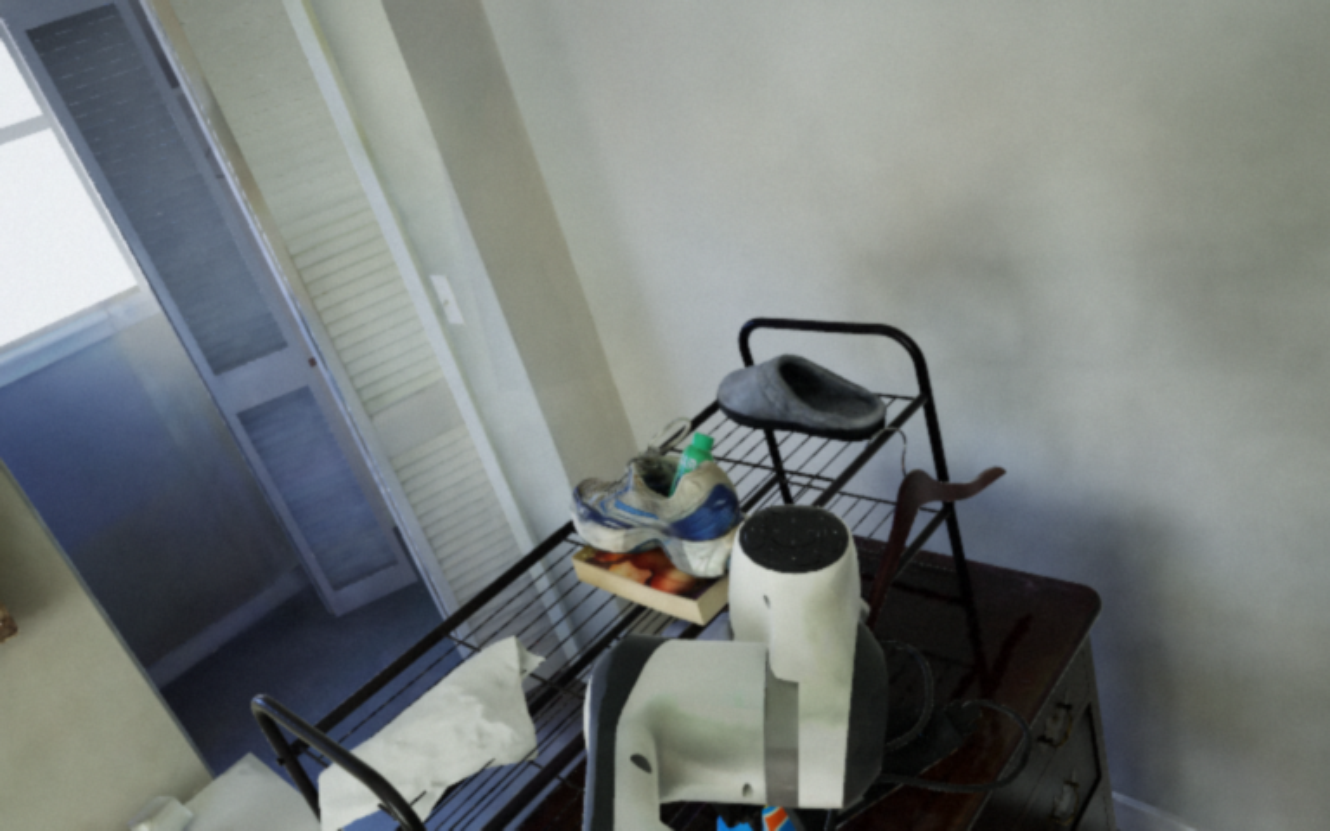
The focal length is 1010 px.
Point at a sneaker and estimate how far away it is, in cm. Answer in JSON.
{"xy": [703, 523], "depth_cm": 100.0}
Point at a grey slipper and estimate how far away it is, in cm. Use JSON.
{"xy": [778, 380], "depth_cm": 126.9}
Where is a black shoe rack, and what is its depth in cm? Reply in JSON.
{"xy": [397, 805], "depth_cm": 79.2}
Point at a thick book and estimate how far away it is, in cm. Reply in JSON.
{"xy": [671, 589], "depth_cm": 102.4}
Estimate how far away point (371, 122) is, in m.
2.002
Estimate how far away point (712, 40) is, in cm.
160.4
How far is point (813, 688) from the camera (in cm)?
58.0
